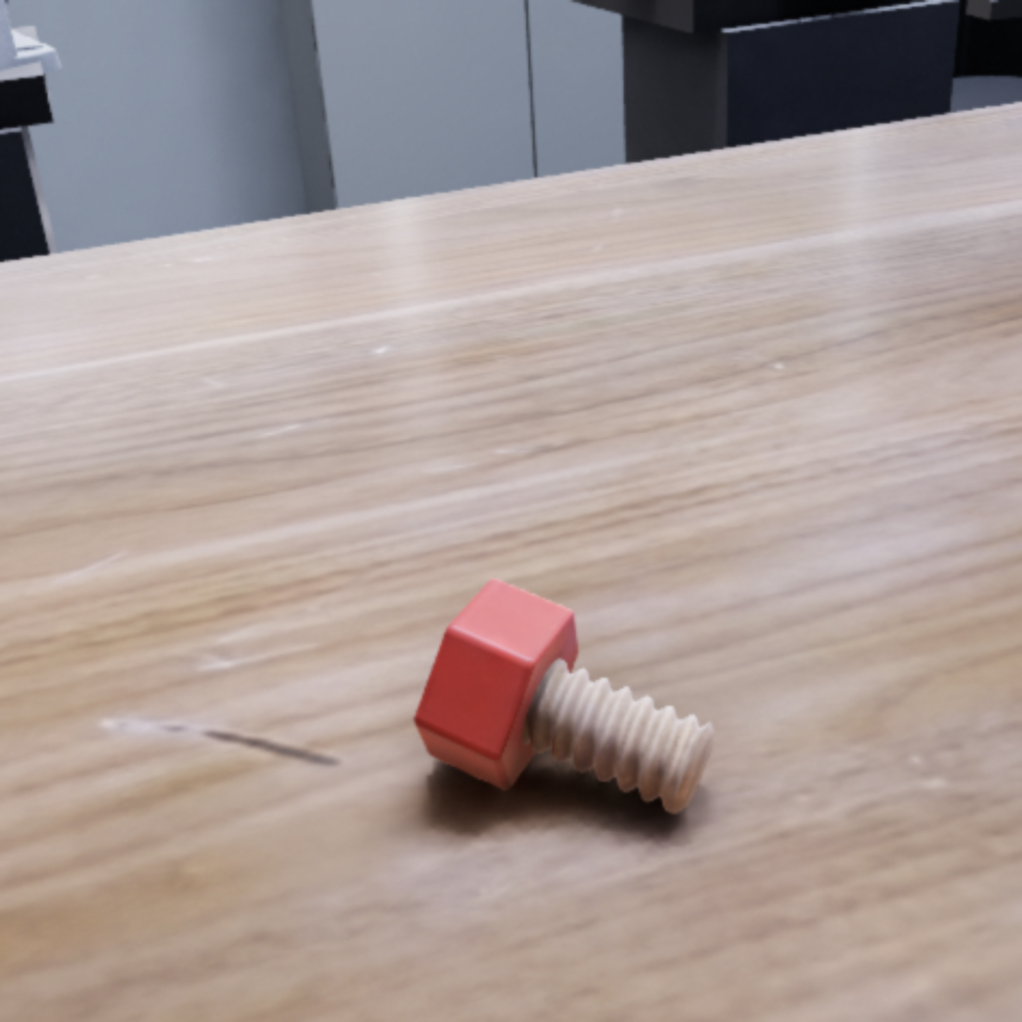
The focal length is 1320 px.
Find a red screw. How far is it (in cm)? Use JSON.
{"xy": [501, 648], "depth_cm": 16.1}
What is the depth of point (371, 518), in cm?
24.2
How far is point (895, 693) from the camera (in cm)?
18.3
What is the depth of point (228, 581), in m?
0.226
